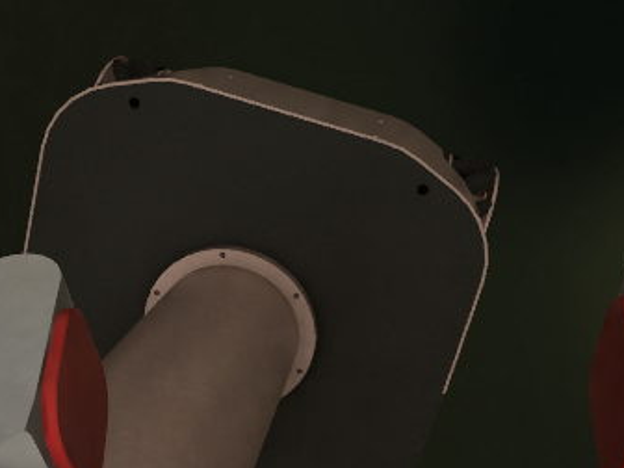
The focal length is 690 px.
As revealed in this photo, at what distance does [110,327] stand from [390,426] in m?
0.336

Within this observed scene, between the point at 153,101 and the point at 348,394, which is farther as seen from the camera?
the point at 348,394

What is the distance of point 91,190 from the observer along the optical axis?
745 mm

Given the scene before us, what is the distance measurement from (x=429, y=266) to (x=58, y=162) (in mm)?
407

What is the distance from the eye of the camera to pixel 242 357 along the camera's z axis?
22.95 inches

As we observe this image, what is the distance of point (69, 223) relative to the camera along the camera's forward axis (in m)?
0.761

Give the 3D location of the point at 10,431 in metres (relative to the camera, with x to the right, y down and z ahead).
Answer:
(-0.046, 0.030, 0.107)

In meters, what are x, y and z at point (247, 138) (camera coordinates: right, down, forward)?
(-0.065, -0.097, 0.703)

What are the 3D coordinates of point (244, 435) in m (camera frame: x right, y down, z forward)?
(-0.051, 0.153, 0.525)

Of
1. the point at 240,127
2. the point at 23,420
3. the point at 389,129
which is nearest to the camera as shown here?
the point at 23,420

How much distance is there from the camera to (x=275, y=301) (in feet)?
2.314

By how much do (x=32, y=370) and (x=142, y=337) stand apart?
47.0cm

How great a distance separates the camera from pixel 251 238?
28.89 inches

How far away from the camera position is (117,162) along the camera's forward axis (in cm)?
73.2

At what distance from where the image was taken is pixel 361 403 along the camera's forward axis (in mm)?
771

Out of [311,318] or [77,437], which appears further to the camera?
[311,318]

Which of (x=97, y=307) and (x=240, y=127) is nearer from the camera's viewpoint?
(x=240, y=127)

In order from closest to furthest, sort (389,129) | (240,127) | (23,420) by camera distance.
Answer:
(23,420), (240,127), (389,129)

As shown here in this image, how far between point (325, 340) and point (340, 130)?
0.230 meters

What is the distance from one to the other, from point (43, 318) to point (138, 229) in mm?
640

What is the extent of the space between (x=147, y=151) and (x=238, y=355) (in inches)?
10.23

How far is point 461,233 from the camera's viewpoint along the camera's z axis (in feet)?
2.289

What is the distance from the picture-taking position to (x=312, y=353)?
74.9cm
